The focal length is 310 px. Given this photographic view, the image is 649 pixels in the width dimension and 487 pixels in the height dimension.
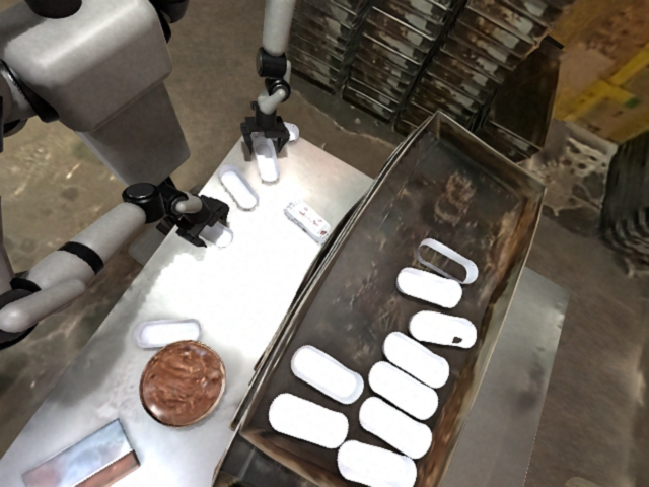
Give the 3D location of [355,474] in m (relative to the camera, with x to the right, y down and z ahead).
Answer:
(0.058, 0.433, 0.588)

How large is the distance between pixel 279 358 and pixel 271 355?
135 millimetres

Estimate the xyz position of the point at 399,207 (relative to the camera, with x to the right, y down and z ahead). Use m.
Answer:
(0.179, -0.087, 0.755)

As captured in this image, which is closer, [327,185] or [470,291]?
[470,291]

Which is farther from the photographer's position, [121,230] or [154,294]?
[154,294]

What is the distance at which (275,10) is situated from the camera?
64.4 cm

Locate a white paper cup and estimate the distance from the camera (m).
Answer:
(266,146), 0.990 m

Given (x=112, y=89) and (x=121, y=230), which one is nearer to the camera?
(x=112, y=89)

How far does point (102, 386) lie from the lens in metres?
0.735

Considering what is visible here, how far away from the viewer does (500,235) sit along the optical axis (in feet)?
2.632

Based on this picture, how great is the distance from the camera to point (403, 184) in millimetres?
779

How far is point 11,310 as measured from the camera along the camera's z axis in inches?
14.21

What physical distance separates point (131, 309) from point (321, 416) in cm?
54.2

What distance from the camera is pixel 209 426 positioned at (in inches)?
29.68

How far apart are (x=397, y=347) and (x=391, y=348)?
0.012 metres

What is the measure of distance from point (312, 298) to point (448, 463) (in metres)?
0.390

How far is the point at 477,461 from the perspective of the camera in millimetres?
851

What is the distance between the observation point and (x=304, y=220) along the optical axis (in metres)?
0.890
